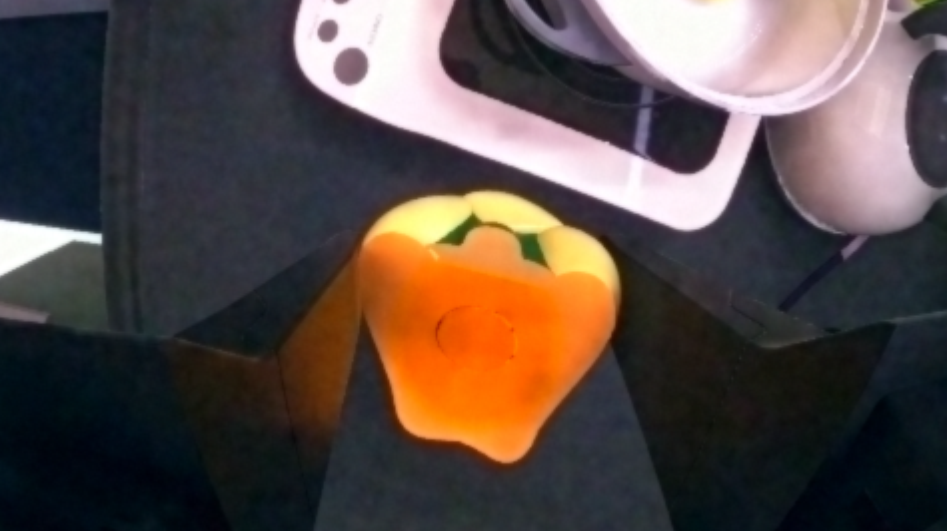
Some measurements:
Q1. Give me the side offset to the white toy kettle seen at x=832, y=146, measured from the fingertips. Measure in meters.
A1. right 0.154 m

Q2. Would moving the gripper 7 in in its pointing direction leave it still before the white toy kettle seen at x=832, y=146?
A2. no

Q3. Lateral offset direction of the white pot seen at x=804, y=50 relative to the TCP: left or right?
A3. right

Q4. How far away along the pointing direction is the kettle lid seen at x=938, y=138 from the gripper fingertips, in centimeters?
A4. 4.5 cm

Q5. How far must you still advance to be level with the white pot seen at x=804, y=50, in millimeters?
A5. 63 mm

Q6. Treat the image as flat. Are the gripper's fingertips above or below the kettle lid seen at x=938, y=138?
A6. below

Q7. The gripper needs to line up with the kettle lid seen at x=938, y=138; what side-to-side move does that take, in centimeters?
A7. right 18.9 cm

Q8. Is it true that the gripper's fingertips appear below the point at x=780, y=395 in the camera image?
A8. no

